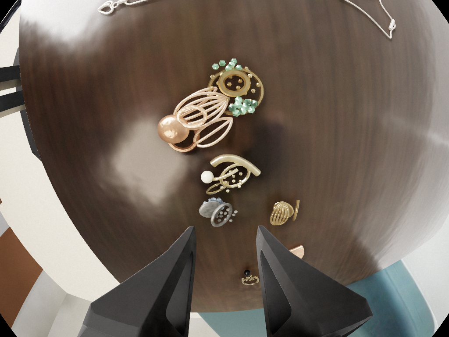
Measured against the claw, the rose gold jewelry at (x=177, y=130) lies left.
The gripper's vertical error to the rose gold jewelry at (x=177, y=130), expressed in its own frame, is 60 mm up.
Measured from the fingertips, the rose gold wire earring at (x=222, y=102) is 75 mm away.
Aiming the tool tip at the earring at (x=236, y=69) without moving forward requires 5 mm to the right and 90 mm up.
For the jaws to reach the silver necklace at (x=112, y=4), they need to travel 67 mm to the left, 142 mm up and 19 mm forward.
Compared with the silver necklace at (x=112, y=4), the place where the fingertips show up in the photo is lower.
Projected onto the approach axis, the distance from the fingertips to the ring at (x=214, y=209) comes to 12 mm.
